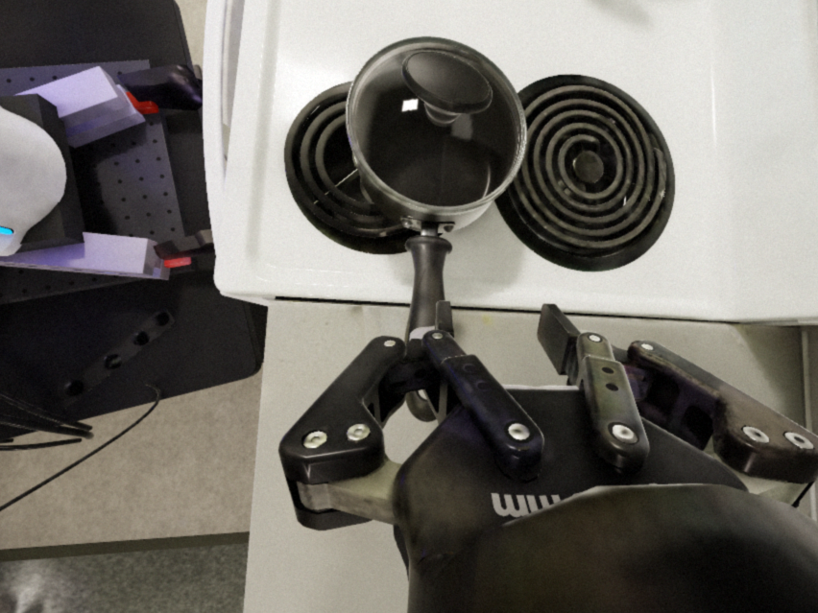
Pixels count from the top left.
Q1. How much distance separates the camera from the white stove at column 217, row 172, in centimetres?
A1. It's about 35.2 cm away.

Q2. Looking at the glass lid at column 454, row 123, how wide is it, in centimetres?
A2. About 15.0 cm across.

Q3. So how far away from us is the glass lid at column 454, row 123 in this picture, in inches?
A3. Estimated at 9.5 in.

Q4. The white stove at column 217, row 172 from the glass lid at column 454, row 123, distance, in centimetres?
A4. That's roughly 28.6 cm.

